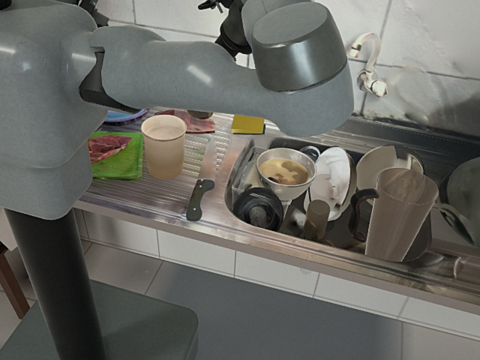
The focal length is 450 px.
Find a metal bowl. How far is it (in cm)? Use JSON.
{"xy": [295, 173], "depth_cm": 122.1}
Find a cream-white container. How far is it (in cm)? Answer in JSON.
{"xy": [170, 130], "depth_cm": 114.4}
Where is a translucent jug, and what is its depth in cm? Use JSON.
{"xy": [386, 238], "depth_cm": 107.6}
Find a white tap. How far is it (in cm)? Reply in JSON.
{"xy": [369, 79], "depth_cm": 121.4}
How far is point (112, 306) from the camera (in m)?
1.58
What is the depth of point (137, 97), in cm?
62.4
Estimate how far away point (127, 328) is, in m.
1.52
